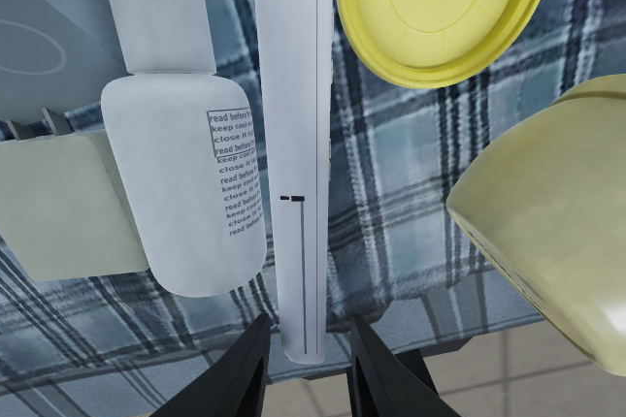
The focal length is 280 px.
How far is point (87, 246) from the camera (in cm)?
9.9
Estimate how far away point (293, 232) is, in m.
0.077
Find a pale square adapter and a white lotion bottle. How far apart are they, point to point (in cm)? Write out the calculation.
Pale square adapter: at (55, 208), depth ≈ 9.2 cm
White lotion bottle: at (210, 229), depth ≈ 7.9 cm
Difference across the image ≈ 5.6 cm
Depth difference = 9.2 - 7.9 = 1.3 cm
Total distance = √(difference across the image² + depth difference²) = √(5.6² + 1.3²) = 5.7 cm
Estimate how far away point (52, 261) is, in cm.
10.1
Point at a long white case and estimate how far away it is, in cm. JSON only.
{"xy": [281, 8], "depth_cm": 5.5}
